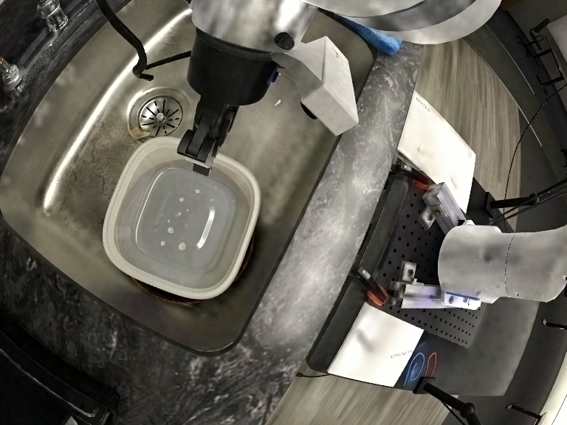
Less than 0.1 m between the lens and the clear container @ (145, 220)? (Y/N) N.
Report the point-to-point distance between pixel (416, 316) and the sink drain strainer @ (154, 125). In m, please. 0.643 m.
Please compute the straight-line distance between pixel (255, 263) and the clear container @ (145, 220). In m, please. 0.172 m.
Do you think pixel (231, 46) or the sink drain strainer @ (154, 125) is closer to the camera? Pixel (231, 46).
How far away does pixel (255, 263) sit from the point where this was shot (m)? 0.371 m.
